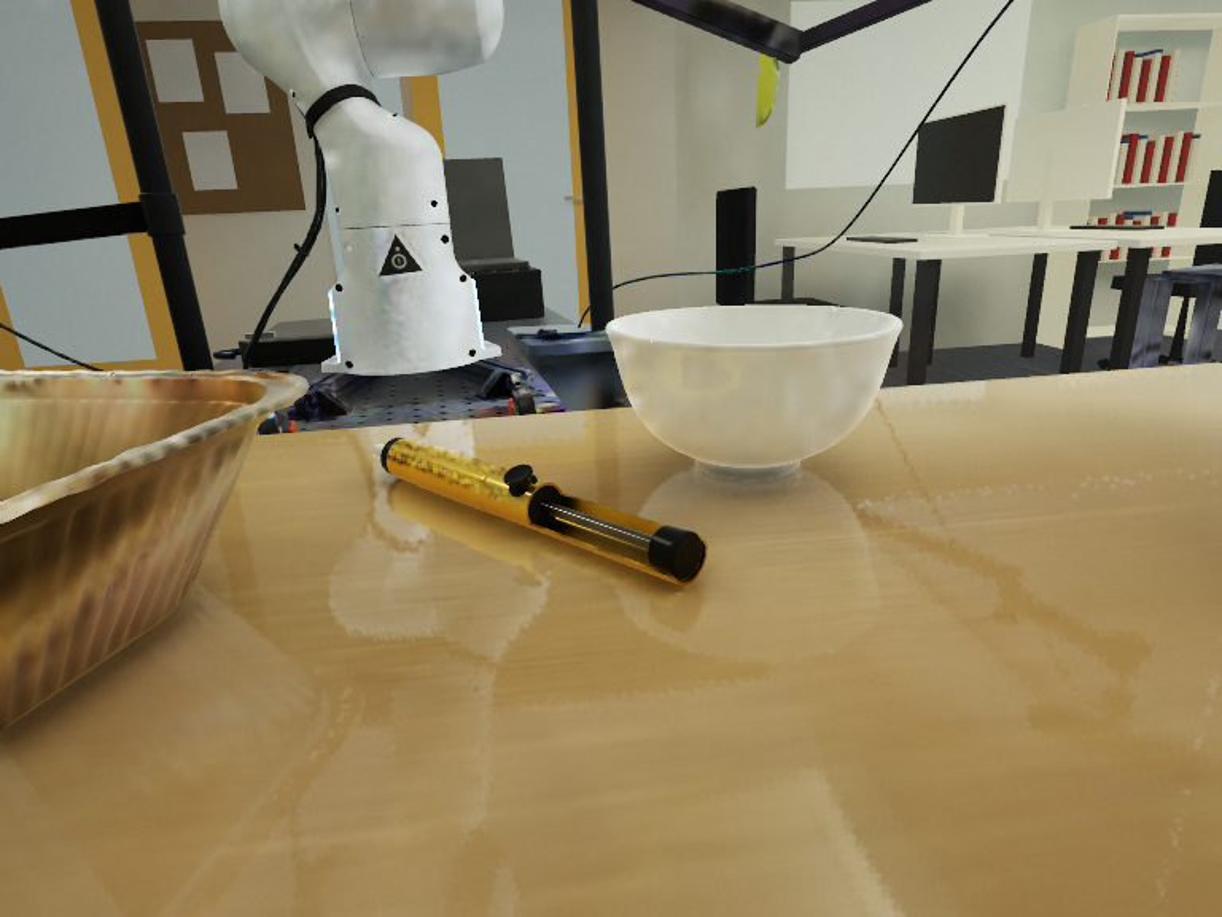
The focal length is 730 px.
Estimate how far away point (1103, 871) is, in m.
0.129
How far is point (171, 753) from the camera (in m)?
0.169
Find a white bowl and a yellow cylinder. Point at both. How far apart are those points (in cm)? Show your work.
White bowl: pixel (689, 371), depth ≈ 27.9 cm
Yellow cylinder: pixel (629, 537), depth ≈ 24.6 cm
Gap in the image plane ≈ 6.4 cm
Depth gap = 27.9 − 24.6 = 3.3 cm
Distance = √(gap in the image plane² + depth gap²) = √(6.4² + 3.3²) = 7.2 cm
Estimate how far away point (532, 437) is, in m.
0.399
